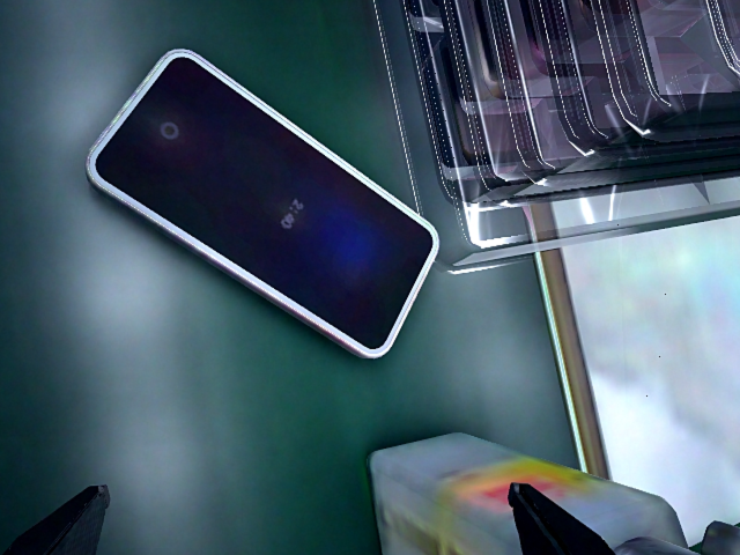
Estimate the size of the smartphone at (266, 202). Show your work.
True size ~ 15.7 cm
Endpoints: (122, 106), (413, 300)
Apparent size = sqrt((413 - 122)**2 + (300 - 106)**2) = 350 px
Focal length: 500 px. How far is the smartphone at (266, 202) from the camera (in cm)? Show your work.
Depth = focal length * true size / apparent size = 500 * 15.7 / 350 = 22.4 cm
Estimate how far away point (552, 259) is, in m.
0.284
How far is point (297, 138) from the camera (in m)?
0.233
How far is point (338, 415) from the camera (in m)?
0.234
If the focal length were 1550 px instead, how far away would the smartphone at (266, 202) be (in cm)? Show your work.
Depth = focal length * true size / apparent size = 1550 * 15.7 / 350 = 69.5 cm
